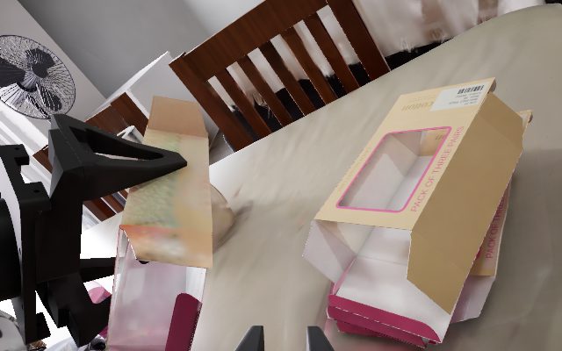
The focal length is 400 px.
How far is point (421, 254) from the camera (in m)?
0.25
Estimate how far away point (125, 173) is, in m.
0.22
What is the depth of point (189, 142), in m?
0.30
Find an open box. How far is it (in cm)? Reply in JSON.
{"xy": [164, 209], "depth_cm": 22.3}
